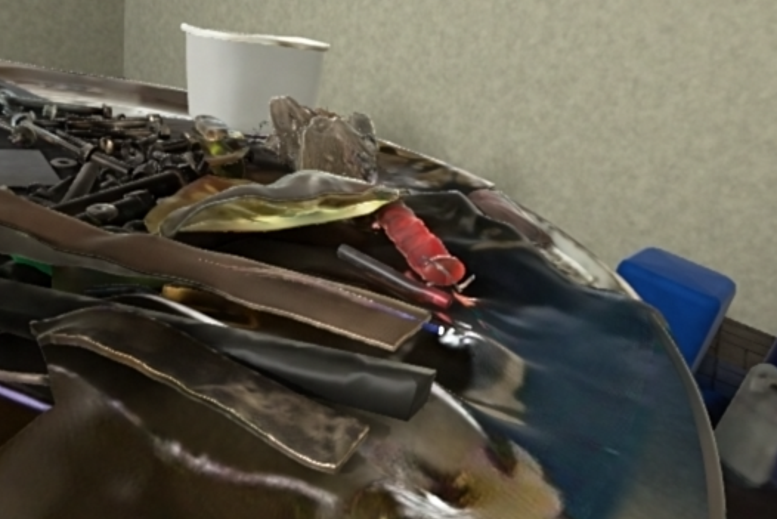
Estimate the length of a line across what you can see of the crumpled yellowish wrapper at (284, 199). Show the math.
Physical size ≈ 12.5 cm
Endpoints: (152, 208), (410, 191)
Size in pixels = √((410 − 152)² + (208 − 191)²) = 259 px
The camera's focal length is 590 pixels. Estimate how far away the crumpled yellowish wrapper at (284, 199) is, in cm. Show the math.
Depth = focal length × physical size ÷ size in pixels = 590 × 12.5 ÷ 259 = 28.5 cm
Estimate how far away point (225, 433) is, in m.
0.156
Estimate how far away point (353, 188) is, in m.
0.278
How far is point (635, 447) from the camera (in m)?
0.186
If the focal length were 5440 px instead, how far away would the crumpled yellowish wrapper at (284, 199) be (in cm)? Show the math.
Depth = focal length × physical size ÷ size in pixels = 5440 × 12.5 ÷ 259 = 262.5 cm
